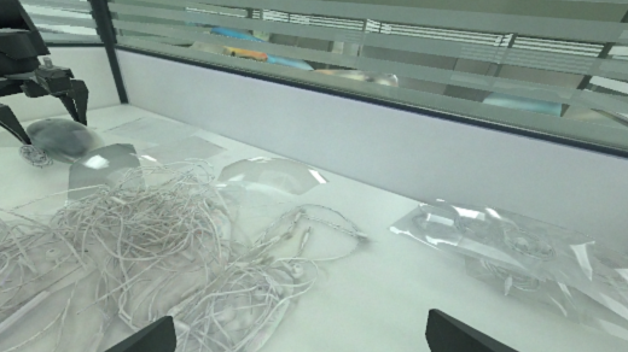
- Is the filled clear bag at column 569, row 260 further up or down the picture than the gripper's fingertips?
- The filled clear bag at column 569, row 260 is further up in the picture.
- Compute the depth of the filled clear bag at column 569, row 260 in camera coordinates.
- That's 23.6 cm.
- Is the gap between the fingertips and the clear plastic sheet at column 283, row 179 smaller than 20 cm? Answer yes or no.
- no
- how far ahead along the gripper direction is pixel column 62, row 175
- Pixel column 62, row 175: 28.3 cm.
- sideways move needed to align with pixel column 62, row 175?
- Something like 34.0 cm left.
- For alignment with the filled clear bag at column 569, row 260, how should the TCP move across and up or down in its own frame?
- Move the gripper 25.4 cm right and 5.1 cm down.
